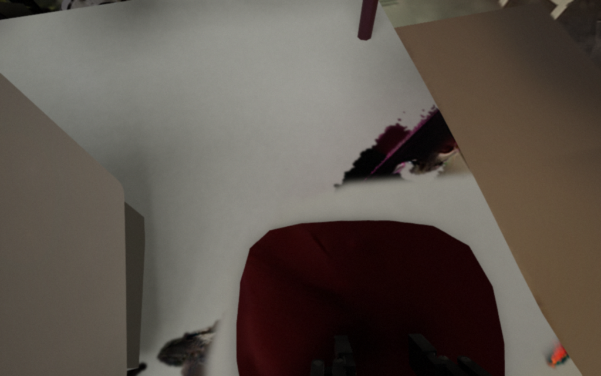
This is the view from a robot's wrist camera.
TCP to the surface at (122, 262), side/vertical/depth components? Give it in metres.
left 0.150 m, up 0.050 m, forward 0.006 m
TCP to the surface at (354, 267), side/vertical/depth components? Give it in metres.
left 0.006 m, up 0.039 m, forward 0.046 m
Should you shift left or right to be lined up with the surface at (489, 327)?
right
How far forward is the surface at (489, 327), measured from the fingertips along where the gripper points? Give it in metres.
0.041 m
